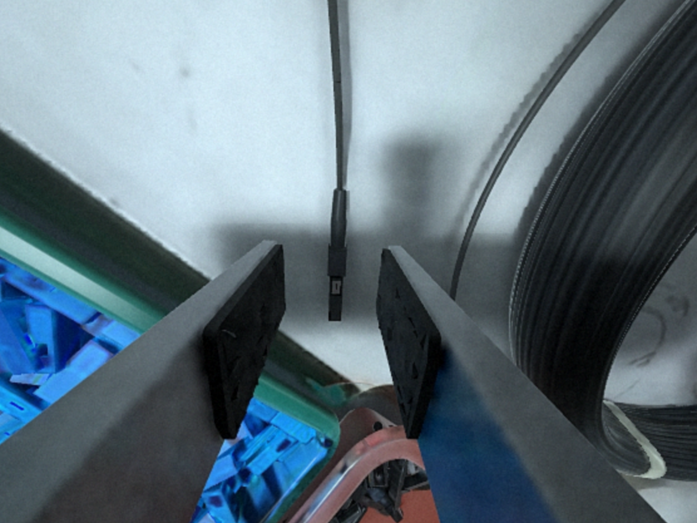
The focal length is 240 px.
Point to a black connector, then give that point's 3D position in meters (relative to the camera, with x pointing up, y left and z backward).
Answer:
(334,302), at (-0.019, 0.006, -0.114)

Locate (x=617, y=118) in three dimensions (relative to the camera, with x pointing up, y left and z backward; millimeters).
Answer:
(40, -76, -67)

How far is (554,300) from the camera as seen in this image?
0.277 ft

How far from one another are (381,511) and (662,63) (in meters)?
0.268

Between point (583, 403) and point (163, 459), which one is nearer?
point (163, 459)

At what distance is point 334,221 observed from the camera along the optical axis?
9.5cm

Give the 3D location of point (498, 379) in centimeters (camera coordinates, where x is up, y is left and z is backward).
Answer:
(-1.4, -1.8, -2.8)

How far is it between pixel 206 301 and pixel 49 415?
20 mm

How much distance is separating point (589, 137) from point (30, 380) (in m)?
0.214

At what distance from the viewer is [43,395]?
91 mm

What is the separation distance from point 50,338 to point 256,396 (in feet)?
0.245

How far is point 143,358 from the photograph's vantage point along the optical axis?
29 mm

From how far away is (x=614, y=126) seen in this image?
0.068 metres

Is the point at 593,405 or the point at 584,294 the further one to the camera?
the point at 593,405

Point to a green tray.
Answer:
(92,279)

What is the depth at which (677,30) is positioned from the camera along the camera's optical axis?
60mm

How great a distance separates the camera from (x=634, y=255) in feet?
0.223

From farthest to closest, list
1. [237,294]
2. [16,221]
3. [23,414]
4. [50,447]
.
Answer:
[23,414] → [16,221] → [237,294] → [50,447]

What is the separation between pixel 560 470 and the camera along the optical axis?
0.020m
